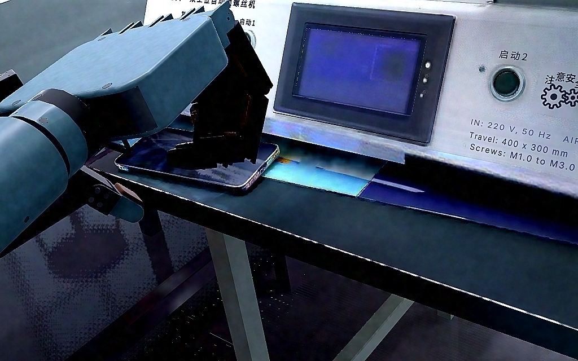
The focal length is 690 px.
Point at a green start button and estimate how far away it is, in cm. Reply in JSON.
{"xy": [503, 82], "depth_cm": 47.6}
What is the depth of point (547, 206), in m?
0.506
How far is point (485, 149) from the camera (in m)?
0.484
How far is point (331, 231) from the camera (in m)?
0.520
